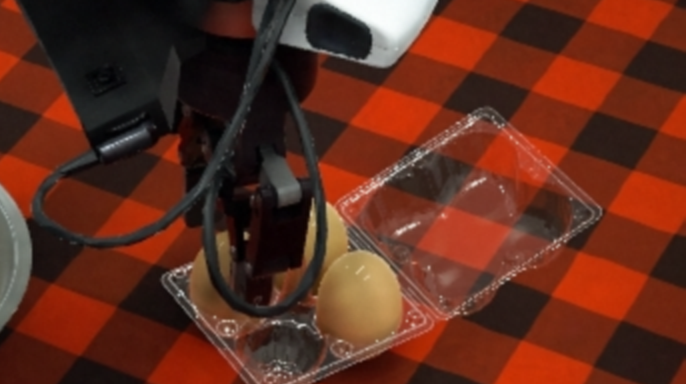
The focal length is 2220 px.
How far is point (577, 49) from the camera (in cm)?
137.4
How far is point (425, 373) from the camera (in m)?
1.18
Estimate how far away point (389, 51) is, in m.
0.98
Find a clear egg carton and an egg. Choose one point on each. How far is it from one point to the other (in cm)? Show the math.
Clear egg carton: pixel (489, 171), depth ≈ 125.6 cm
Egg: pixel (357, 285), depth ≈ 113.8 cm
Difference across the image ≈ 10.8 cm
Depth difference = 125.6 − 113.8 = 11.8 cm
Straight-line distance = √(difference across the image² + depth difference²) = √(10.8² + 11.8²) = 16.0 cm
